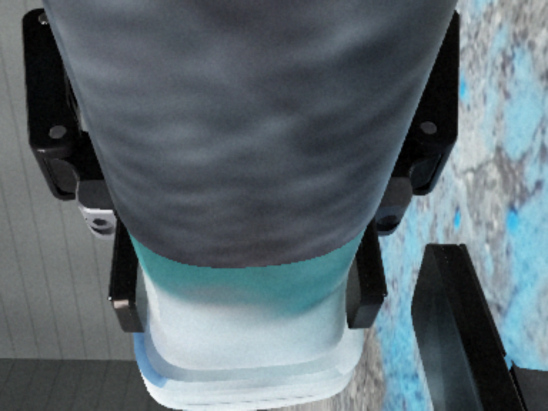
Between pixel <47, 94> and pixel <44, 156>, what's the distance (centimeters)? Format: JSON -> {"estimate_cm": 2}
Between pixel <435, 313> and pixel <404, 36>, what's the distance (centimeters)? Format: JSON -> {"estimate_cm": 6}
Between pixel <261, 49> and pixel <387, 220>, what's the distance (centimeters)? Format: JSON -> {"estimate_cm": 12}
Looking at this photo, what's the depth of pixel <47, 94> (centimeters)? Format: JSON -> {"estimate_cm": 18}
distance camera pixel <387, 220>
[centimeters] Format: JSON -> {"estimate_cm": 18}
What distance separates pixel <435, 313> from the camera (centimeters)? Format: JSON -> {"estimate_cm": 12}
From the camera's point of view, is pixel <44, 156> more than 10 centimeters away? Format: JSON -> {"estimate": true}
How far is pixel <261, 49> from where the picture was taken (centimeters)? Format: JSON -> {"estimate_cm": 6}
